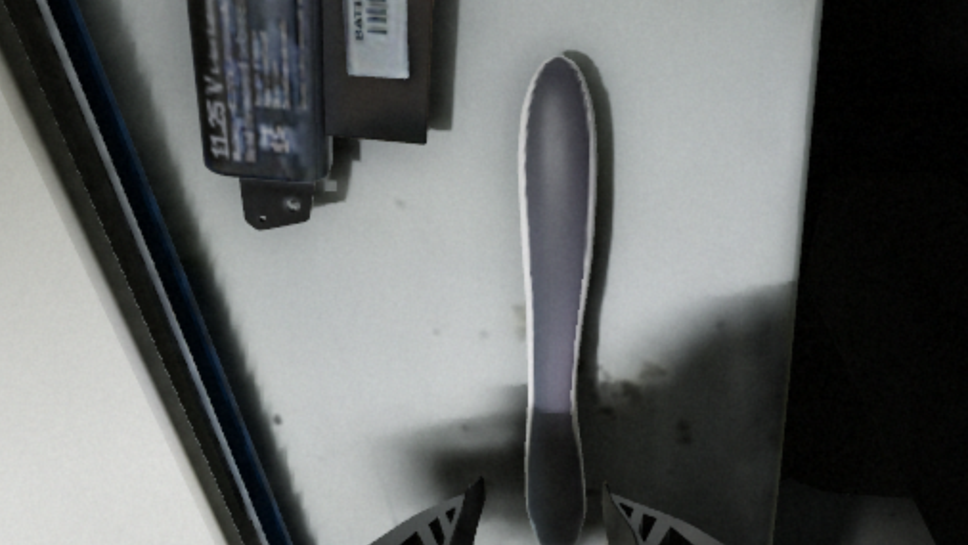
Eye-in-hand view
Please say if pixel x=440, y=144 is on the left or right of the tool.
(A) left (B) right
A
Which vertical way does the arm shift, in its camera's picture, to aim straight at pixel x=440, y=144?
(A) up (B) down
A
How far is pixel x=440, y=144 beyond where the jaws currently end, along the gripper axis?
0.6 inches
